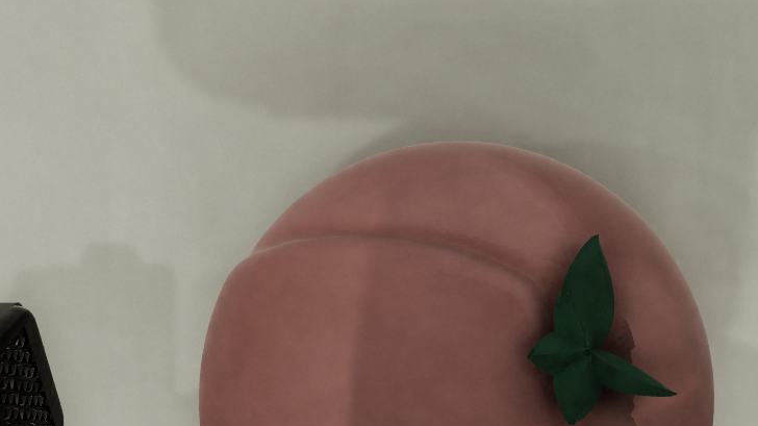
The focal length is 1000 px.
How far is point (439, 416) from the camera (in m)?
0.096
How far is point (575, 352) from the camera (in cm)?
9.6
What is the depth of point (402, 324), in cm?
9.7
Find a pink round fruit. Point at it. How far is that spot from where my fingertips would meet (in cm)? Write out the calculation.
Where the fingertips would meet: pixel (431, 359), depth: about 12.7 cm
Pink round fruit: pixel (528, 311), depth: about 9.9 cm
Ahead = object depth - fingertip depth = 9.9 - 12.7 = -2.8 cm
Right of the fingertips: about 1.0 cm
Down from the fingertips: about -0.6 cm
Distance = sqrt(ahead^2 + right^2 + down^2) = sqrt((-2.8)^2 + 1.0^2 + (-0.6)^2) = 3.0 cm
